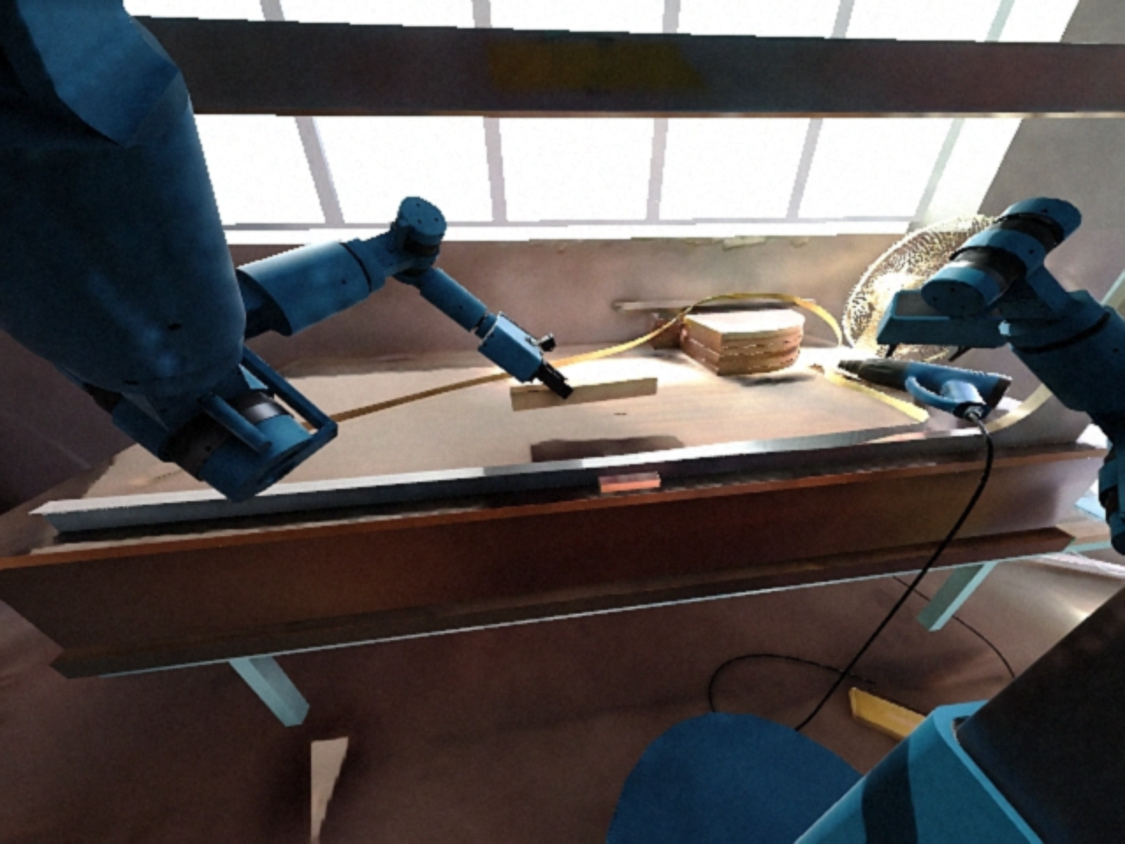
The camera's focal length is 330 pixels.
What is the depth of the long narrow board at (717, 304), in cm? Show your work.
True size ≈ 60.6 cm
Edges: (611, 309), (794, 301)
Size in pixels = √((794 - 611)² + (309 - 301)²) = 183 px
Depth = focal length · true size / size in pixels = 330 · 60.6 / 183 = 109.3 cm
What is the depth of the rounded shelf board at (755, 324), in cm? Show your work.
True size ≈ 28.9 cm
Edges: (694, 328), (803, 322)
Size in pixels = √((803 - 694)² + (328 - 322)²) = 109 px
Depth = focal length · true size / size in pixels = 330 · 28.9 / 109 = 87.5 cm
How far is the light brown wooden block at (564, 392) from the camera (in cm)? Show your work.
True size ≈ 25.5 cm
Edges: (511, 399), (657, 382)
Size in pixels = √((657 - 511)² + (399 - 382)²) = 147 px
Depth = focal length · true size / size in pixels = 330 · 25.5 / 147 = 57.2 cm
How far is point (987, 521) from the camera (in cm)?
63.4
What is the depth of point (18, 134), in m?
0.08
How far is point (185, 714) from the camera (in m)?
0.92
